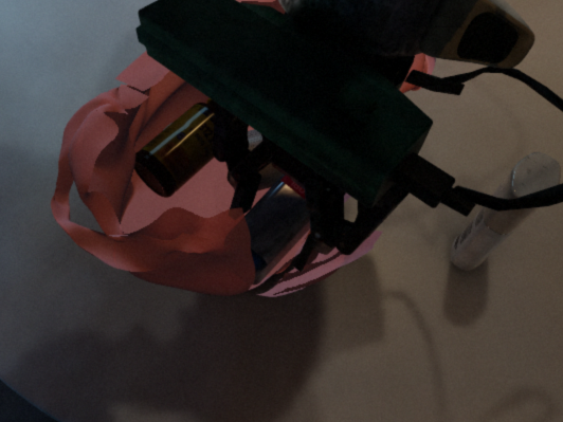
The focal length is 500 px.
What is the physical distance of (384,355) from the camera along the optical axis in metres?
0.400

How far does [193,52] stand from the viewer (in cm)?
20.9

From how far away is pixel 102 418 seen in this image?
14.34 inches

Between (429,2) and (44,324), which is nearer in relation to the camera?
(429,2)

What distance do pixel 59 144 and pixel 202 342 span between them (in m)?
0.245

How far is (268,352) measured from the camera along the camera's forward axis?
39.5 cm

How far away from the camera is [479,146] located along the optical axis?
0.508 metres

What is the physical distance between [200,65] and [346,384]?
0.907 feet

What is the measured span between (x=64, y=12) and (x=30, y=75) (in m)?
0.100

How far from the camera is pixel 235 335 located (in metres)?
0.400

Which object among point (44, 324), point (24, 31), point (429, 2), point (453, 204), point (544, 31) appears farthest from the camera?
point (544, 31)

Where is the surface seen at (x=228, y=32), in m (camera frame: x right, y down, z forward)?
(-0.023, -0.076, 0.215)

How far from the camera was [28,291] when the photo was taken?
0.408 meters

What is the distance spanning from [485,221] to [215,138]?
209 millimetres

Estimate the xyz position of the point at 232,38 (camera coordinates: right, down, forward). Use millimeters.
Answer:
(-21, -73, 213)

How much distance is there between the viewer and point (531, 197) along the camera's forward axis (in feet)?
0.643

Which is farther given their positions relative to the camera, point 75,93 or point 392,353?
point 75,93
